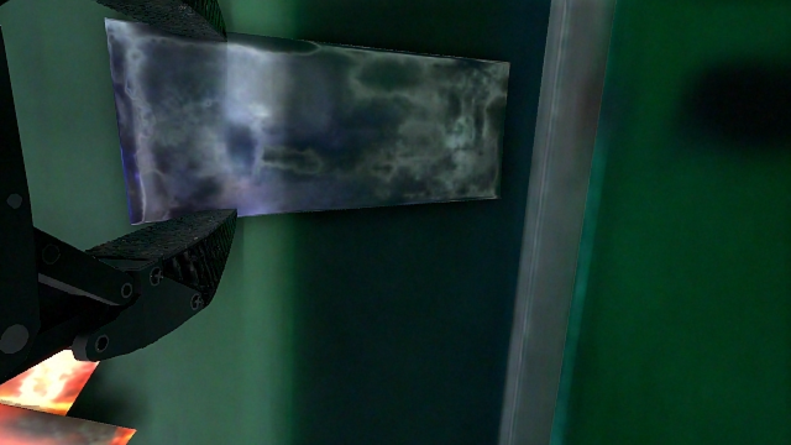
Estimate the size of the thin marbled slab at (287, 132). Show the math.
Physical size ~ 19.0 cm
Opposite edges: (117, 121), (502, 146)
Apparent size = sqrt((502 - 117)**2 + (146 - 121)**2) = 386 px
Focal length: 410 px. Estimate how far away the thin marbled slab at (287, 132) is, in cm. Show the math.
Distance = focal length * physical size / apparent size = 410 * 19.0 / 386 = 20.2 cm
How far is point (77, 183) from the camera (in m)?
0.165
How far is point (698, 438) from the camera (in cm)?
23.5
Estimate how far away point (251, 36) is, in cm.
17.5
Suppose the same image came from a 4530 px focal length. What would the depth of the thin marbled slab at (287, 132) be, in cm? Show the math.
Distance = focal length * physical size / apparent size = 4530 * 19.0 / 386 = 223.0 cm
